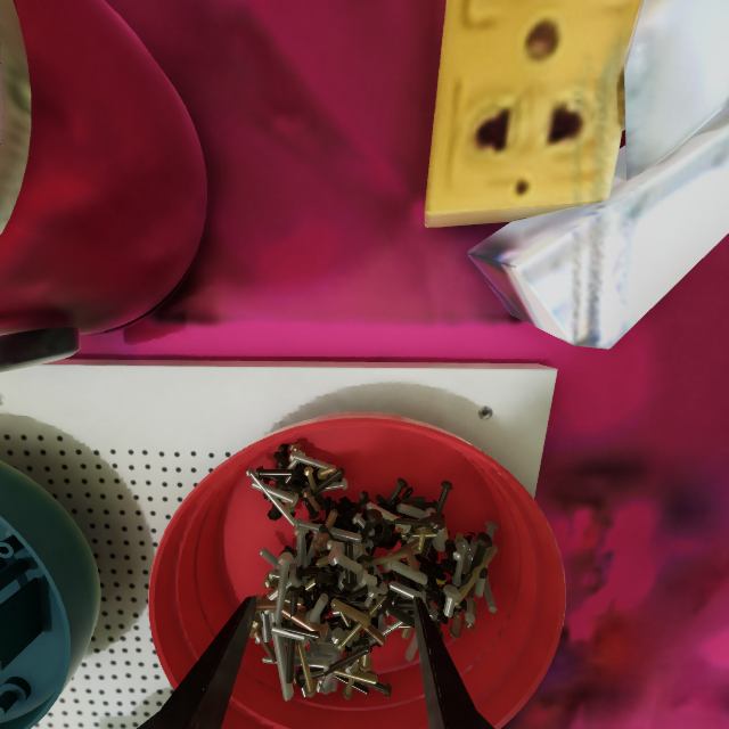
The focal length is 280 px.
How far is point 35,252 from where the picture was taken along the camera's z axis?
0.205 feet

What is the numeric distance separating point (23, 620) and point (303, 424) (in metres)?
0.12

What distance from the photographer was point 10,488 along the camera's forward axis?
0.09 metres

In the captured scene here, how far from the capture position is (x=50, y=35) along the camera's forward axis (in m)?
0.05

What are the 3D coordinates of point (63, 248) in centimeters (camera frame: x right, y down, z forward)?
(-7.2, -2.8, 6.7)

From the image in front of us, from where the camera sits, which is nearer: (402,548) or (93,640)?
(402,548)

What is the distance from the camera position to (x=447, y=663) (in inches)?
2.49

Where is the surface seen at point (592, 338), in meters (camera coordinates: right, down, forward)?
(0.072, -0.008, 0.088)

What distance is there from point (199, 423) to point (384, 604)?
96mm

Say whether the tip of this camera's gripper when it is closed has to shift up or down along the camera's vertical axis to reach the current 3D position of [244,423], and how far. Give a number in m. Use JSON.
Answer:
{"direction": "up", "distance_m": 0.049}

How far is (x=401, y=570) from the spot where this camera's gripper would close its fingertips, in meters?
0.03

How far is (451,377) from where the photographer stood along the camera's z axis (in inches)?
4.10

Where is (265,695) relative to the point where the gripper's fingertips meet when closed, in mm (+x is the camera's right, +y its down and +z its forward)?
(-30, 58, 25)

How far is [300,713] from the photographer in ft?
0.36

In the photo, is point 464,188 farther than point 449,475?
No

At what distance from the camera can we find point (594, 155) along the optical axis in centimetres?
8.3

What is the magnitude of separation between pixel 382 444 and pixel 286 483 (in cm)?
3.7

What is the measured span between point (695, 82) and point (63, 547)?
0.776ft

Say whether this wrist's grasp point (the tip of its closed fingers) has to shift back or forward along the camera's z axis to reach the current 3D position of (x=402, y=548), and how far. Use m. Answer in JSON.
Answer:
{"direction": "forward", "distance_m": 0.018}

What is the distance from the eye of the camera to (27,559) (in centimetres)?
9.8

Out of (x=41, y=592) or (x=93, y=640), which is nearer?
(x=41, y=592)

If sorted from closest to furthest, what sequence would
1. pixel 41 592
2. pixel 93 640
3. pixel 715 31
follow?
pixel 715 31 → pixel 41 592 → pixel 93 640

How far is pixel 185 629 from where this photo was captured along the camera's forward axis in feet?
0.32

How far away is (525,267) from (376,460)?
0.272 feet

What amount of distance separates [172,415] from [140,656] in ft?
0.38

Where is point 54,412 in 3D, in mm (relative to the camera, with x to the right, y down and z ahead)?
(-119, 19, 107)

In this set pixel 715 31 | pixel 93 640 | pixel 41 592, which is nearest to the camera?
pixel 715 31
